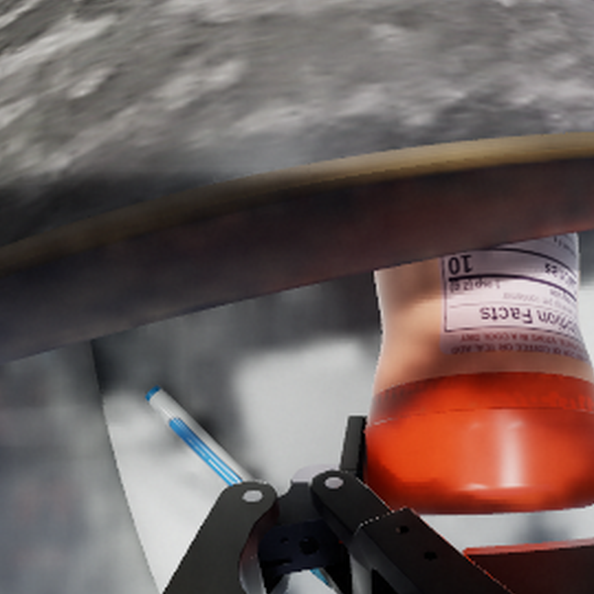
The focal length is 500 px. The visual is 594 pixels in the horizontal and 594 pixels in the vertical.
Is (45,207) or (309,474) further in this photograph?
(309,474)

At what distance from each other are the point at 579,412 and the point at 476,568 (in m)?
0.056

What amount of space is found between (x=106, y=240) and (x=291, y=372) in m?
0.184

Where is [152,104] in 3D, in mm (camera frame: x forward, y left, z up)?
(38, 12, 16)

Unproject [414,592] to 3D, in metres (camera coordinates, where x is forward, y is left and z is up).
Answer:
(0.069, -0.017, -0.048)

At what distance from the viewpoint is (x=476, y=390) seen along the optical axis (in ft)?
0.359

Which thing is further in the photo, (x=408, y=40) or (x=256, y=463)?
(x=256, y=463)

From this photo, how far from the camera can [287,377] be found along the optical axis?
217 millimetres

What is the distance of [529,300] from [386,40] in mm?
100

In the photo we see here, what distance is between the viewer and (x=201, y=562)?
8.4 cm

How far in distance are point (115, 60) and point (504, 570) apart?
9.6 centimetres

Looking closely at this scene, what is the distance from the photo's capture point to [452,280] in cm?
12.8

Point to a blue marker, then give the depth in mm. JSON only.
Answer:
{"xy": [192, 434], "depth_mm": 203}

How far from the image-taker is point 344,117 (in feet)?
0.124

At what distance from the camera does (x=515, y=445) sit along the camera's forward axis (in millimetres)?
101

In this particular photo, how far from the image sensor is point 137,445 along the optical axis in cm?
21.2

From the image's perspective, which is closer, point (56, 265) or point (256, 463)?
point (56, 265)

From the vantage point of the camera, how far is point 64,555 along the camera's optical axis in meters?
0.138
